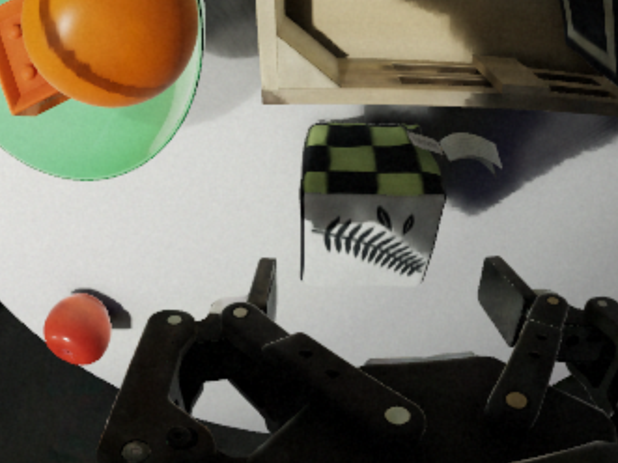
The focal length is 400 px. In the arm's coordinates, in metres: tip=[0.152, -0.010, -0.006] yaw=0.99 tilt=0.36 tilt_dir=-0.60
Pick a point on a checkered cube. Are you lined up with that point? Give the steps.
Checkered cube: at (393, 196)
Going straight down, the gripper lands at: (369, 208)
Gap right in the picture ≈ 0.011 m
Gap up in the picture ≈ 0.007 m
Picture right, in the arm's axes = (cos(yaw), sin(yaw)) = (cos(0.99), sin(0.99)) = (0.549, 0.836)
Picture up, in the arm's axes = (-sin(yaw), cos(yaw)) = (-0.836, 0.549)
Move = gap right × picture right + gap up × picture up = 0.011 × (0.549, 0.836) + 0.007 × (-0.836, 0.549) = (0.000, 0.013) m
New position = tip + move = (0.152, -0.010) + (0.000, 0.013) = (0.152, 0.003) m
Length of the move = √(0.000² + 0.013²) = 0.013 m
Lined up (within 0.02 m)? 0.013 < 0.02, so yes
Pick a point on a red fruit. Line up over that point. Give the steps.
Red fruit: at (66, 333)
Going straight down, the gripper lands at: (369, 208)
Gap right in the picture ≈ -0.270 m
Gap up in the picture ≈ -0.190 m
Picture right, in the arm's axes = (cos(yaw), sin(yaw)) = (cos(0.99), sin(0.99)) = (0.549, 0.836)
Picture up, in the arm's axes = (-sin(yaw), cos(yaw)) = (-0.836, 0.549)
Move = gap right × picture right + gap up × picture up = -0.270 × (0.549, 0.836) + (-0.190) × (-0.836, 0.549) = (0.011, -0.330) m
New position = tip + move = (0.152, -0.010) + (0.011, -0.330) = (0.163, -0.340) m
Length of the move = √(0.011² + (-0.330)²) = 0.330 m
Lined up already (within 0.02 m)? 0.330 ≥ 0.02, so no
